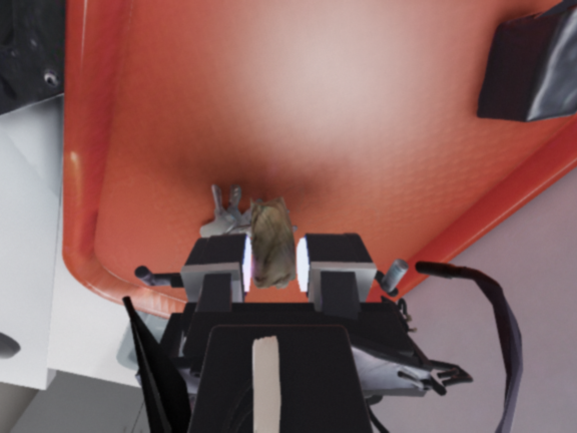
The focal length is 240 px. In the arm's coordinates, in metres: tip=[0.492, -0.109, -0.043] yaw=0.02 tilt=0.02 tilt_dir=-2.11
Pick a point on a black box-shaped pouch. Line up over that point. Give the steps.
Black box-shaped pouch: at (559, 64)
Spot straight below the gripper: (274, 193)
Gap right in the picture ≈ 0.126 m
Gap up in the picture ≈ 0.088 m
Picture right, in the arm's axes = (cos(yaw), sin(yaw)) = (cos(0.02), sin(0.02)) = (1.000, 0.020)
Picture up, in the arm's axes = (-sin(yaw), cos(yaw)) = (-0.020, 1.000)
Move = gap right × picture right + gap up × picture up = 0.126 × (1.000, 0.020) + 0.088 × (-0.020, 1.000) = (0.124, 0.091) m
New position = tip + move = (0.492, -0.109) + (0.124, 0.091) = (0.616, -0.018) m
Length of the move = √(0.124² + 0.091²) = 0.154 m
Lined up before the move (within 0.02 m)? 0.154 ≥ 0.02, so no
